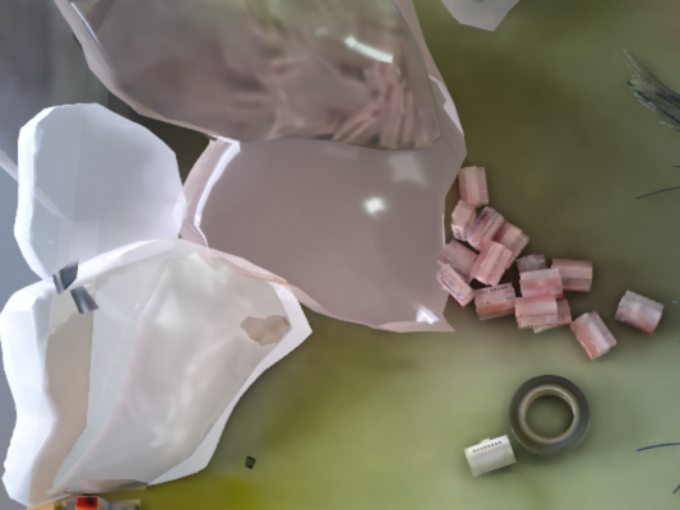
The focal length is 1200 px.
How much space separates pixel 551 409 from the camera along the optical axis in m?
0.907

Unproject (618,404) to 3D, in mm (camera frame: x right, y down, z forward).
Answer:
(208, 112, 899)

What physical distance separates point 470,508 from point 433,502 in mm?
28

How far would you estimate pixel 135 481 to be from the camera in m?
0.940

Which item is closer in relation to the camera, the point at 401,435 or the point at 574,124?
the point at 401,435

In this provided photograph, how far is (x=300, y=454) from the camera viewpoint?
0.931 meters

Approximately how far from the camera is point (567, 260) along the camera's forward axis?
0.933 meters

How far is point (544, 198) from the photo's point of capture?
96.9 centimetres

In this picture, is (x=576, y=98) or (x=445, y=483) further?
(x=576, y=98)

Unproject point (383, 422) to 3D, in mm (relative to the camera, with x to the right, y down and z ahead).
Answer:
(33, 129, 927)

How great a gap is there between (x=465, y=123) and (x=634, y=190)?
0.496ft

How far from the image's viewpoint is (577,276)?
0.926 m

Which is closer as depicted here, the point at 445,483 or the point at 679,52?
the point at 445,483

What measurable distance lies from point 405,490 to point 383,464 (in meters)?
0.026

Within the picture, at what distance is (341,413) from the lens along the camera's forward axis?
0.936 meters

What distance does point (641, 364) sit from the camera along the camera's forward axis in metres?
0.907

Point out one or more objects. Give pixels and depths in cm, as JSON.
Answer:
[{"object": "white housing", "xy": [498, 458], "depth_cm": 88.6}, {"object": "dark grey tape roll", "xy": [518, 425], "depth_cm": 89.0}, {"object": "white container", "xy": [101, 231], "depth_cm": 94.0}, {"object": "connector housing", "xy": [549, 284], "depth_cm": 91.5}]

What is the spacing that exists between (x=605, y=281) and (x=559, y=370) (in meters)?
0.080
